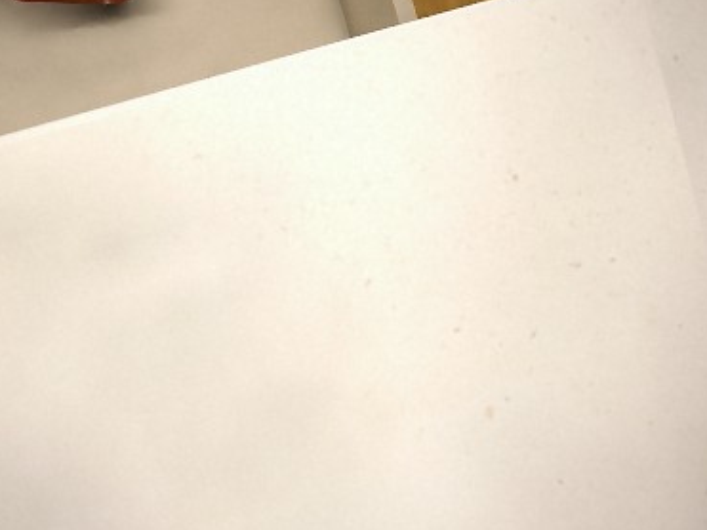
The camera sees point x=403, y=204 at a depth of 500 millimeters.
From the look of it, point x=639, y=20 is 536 millimeters from the camera.
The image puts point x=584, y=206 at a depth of 530 millimeters.
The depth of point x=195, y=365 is 472 millimeters.
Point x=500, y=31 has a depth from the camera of 512 millimeters.
